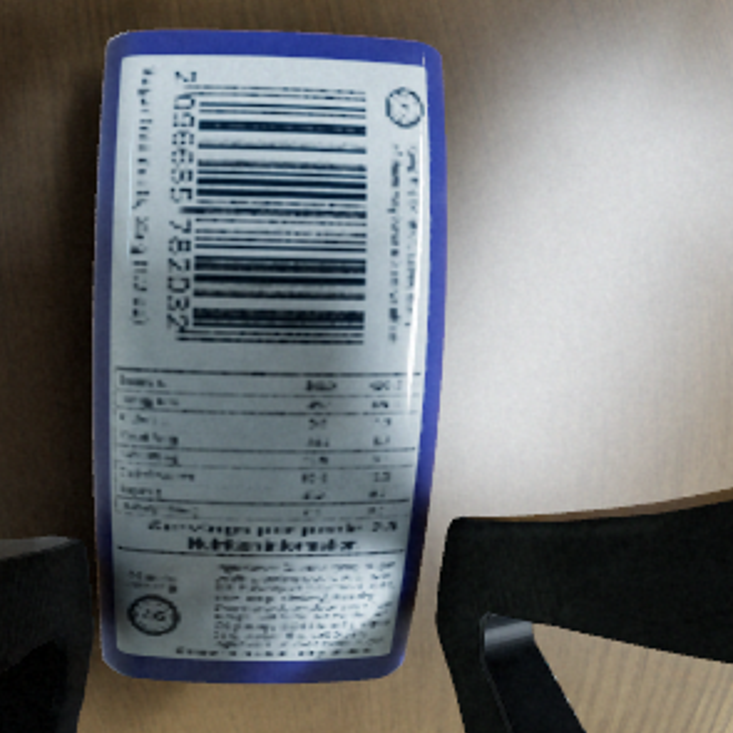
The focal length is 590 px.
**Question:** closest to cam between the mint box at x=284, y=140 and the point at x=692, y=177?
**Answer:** The mint box at x=284, y=140 is in front.

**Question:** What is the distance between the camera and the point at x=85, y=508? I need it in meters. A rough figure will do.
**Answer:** It's roughly 0.08 m from the lens.

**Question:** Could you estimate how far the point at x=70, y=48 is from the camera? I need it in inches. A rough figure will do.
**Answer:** Looks like 3 in.

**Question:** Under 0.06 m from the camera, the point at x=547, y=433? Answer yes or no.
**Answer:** No.

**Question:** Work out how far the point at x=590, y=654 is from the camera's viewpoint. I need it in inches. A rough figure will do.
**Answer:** The depth is 4 in.

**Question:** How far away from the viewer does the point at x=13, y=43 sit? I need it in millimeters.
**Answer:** That's 64 mm.

